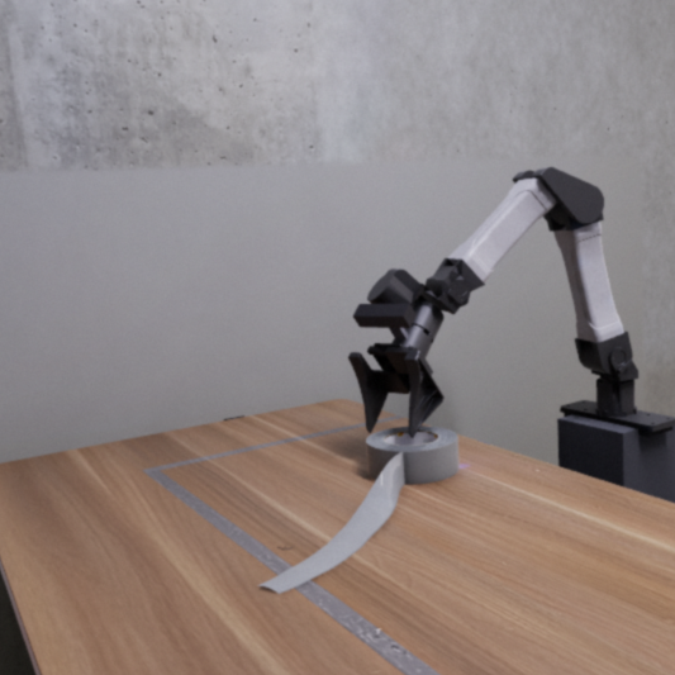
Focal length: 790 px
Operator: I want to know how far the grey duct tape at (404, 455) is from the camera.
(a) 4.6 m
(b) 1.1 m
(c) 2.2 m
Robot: b
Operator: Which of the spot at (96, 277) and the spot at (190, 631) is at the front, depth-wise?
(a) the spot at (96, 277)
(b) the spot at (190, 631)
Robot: b
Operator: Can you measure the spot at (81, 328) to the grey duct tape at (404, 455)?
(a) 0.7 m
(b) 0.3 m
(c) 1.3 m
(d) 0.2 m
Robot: a
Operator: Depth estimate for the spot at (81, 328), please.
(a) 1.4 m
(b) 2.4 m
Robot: a
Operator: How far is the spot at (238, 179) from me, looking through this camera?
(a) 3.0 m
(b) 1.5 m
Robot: b
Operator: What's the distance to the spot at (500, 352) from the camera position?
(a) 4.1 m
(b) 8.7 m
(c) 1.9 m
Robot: c
